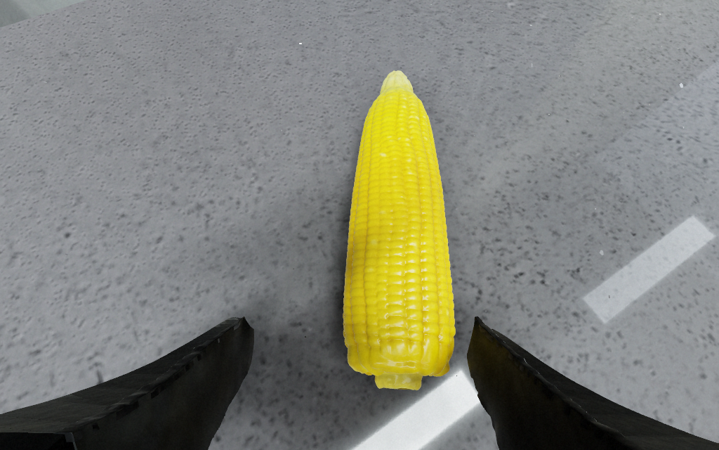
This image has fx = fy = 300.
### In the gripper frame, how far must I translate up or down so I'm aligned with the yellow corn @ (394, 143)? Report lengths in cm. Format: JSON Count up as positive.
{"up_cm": 7.4}

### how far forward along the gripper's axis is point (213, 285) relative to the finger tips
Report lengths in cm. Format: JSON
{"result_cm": 4.2}

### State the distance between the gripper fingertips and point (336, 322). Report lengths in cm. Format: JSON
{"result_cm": 3.8}

